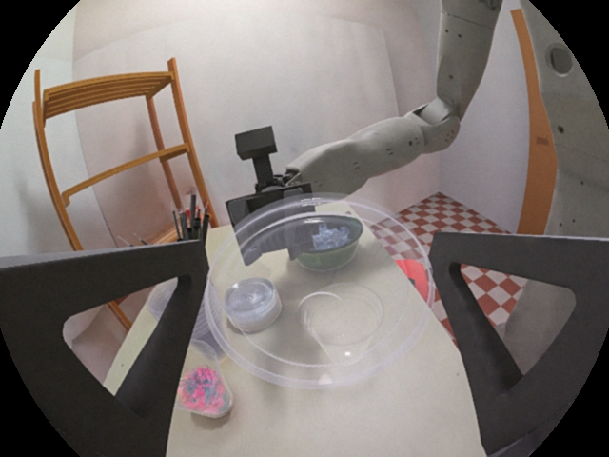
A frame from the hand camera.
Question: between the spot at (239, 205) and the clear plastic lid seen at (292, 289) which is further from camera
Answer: spot at (239, 205)

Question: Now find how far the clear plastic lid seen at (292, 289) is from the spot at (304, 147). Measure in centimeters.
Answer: 157.4

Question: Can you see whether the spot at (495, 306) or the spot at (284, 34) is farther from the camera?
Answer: spot at (284, 34)

